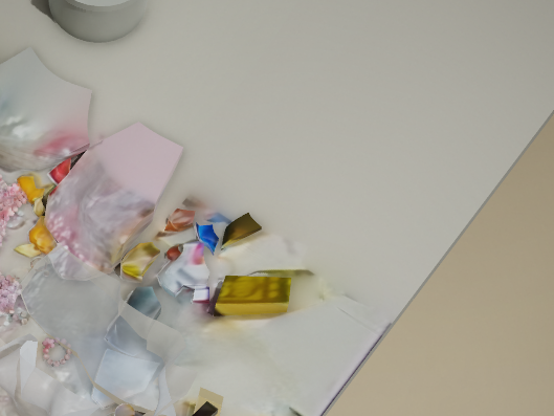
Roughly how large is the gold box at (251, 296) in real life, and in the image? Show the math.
Physical size ≈ 9.6 cm
Edge pixels: (218, 296), (289, 296)
Size in the image = 289 - 218 = 71 px
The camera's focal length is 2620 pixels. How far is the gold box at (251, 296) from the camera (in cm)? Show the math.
Distance from the camera = focal length * physical size / size in the image = 2620 * 9.6 / 71 = 354.3 cm
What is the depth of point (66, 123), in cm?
362.4
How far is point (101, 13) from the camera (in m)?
3.630
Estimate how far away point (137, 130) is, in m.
3.637
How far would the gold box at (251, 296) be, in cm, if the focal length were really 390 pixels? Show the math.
Distance from the camera = focal length * physical size / size in the image = 390 * 9.6 / 71 = 52.7 cm
